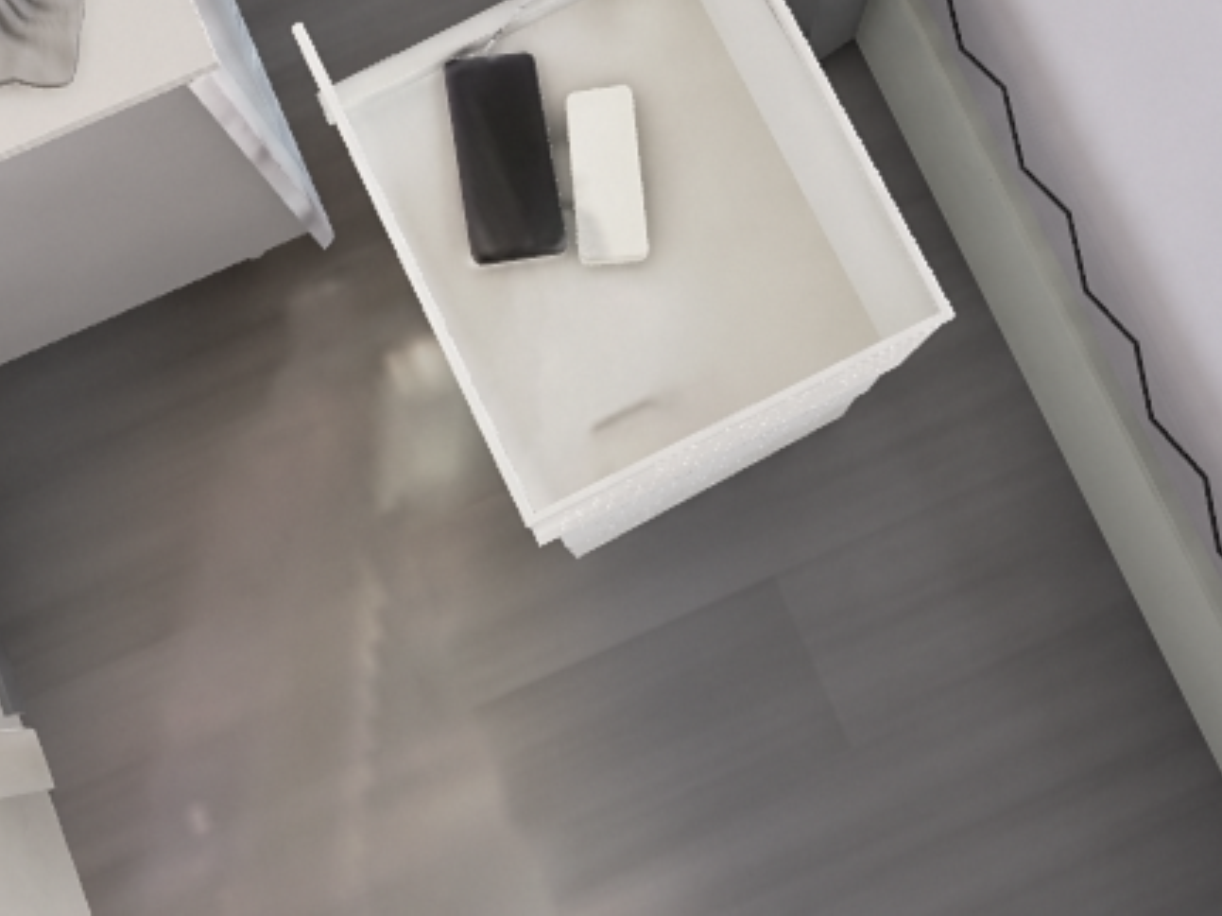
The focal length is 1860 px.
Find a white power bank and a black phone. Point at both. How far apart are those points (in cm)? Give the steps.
White power bank: pixel (599, 163), depth ~ 151.4 cm
Black phone: pixel (508, 103), depth ~ 154.4 cm
Gap across the image ~ 9.0 cm
Depth gap = 154.4 - 151.4 = 3.0 cm
Straight-line distance = sqrt(gap across the image**2 + depth gap**2) = sqrt(9.0**2 + 3.0**2) = 9.5 cm
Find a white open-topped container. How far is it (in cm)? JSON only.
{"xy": [701, 321], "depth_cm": 150.5}
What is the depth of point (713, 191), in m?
1.53
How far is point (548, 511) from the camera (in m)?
1.26
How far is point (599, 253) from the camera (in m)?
1.50
